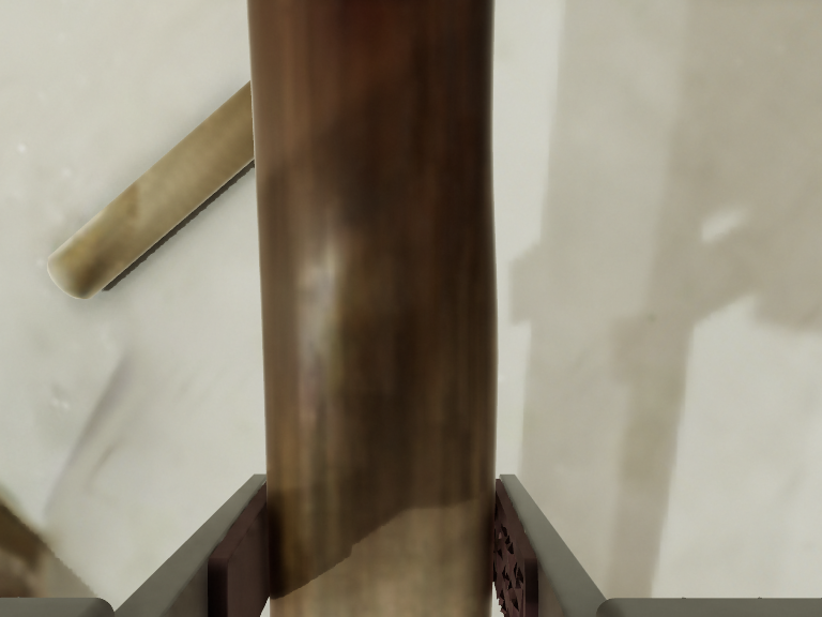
**Question:** Which horizontal and vertical shift centers the end effector on the wooden peg at x=77, y=258? (Unit: mm)
**Answer:** left: 109 millimetres and up: 60 millimetres

**Question:** By how much should the gripper move forward to bring its tips level with the wooden peg at x=77, y=258? (Unit: mm)
**Answer:** 109 millimetres

